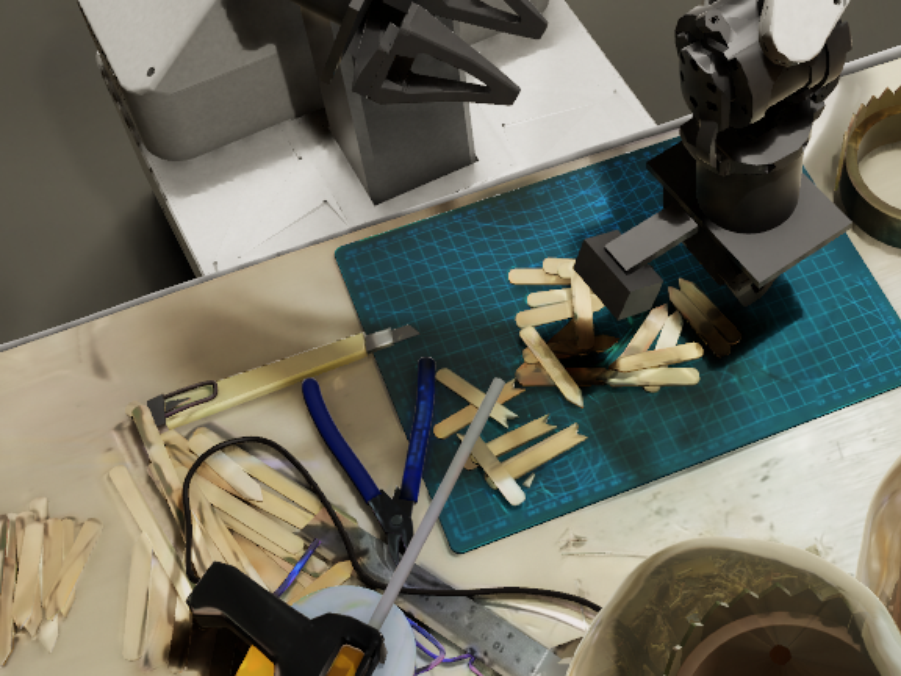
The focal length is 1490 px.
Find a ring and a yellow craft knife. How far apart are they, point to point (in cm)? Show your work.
Ring: pixel (886, 124), depth ≈ 95.7 cm
Yellow craft knife: pixel (238, 388), depth ≈ 88.5 cm
Difference across the image ≈ 43.3 cm
Depth difference = 95.7 − 88.5 = 7.2 cm
Total distance = √(difference across the image² + depth difference²) = √(43.3² + 7.2²) = 43.9 cm
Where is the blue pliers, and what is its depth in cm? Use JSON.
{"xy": [404, 496], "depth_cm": 84.2}
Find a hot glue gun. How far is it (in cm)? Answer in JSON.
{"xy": [276, 654], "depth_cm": 73.8}
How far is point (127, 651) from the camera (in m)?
0.81
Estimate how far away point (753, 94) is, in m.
0.70
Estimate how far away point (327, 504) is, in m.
0.84
